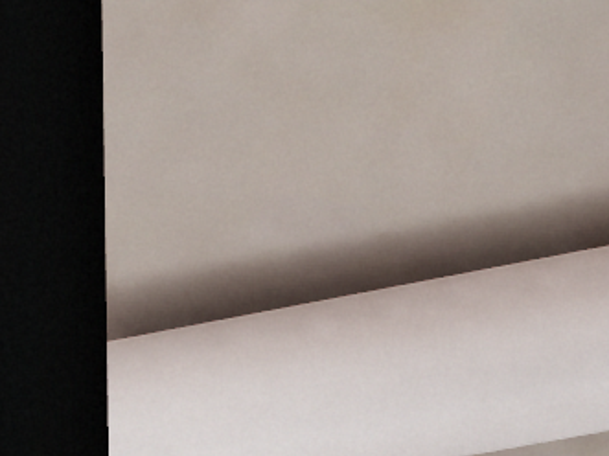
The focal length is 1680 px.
In camera coordinates, the spot at <190, 320> has a depth of 0.312 m.
By my estimate, the spot at <341, 401> is 0.284 m from the camera.
Along the camera's viewing axis, the spot at <420, 455> is 0.289 m out.
distance from the spot at <190, 320> to the spot at <341, 401> is roughly 0.041 m
distance from the spot at <258, 396> to the long white pipe at pixel <348, 392> is roughly 0.015 m
The Euclidean distance from the spot at <525, 418> to the spot at <390, 201> measures 0.044 m.
